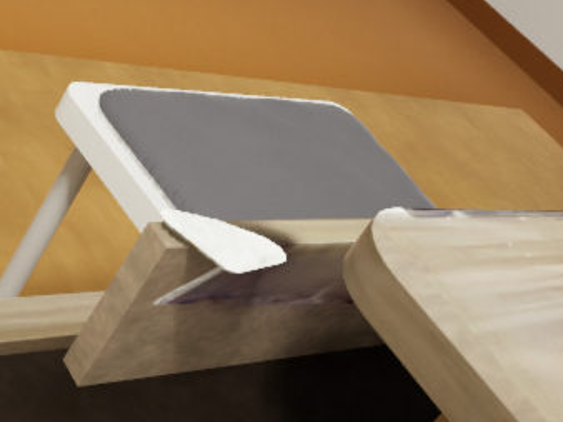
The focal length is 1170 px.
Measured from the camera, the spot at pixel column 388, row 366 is 71 centimetres away.
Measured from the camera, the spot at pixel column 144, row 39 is 238 centimetres away.
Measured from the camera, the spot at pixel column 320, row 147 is 123 centimetres away.
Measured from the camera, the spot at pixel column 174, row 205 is 102 centimetres away.
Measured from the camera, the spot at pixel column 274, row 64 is 265 centimetres away.
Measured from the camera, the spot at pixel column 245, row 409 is 60 centimetres away.
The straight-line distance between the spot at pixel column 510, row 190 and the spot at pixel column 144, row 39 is 98 centimetres.
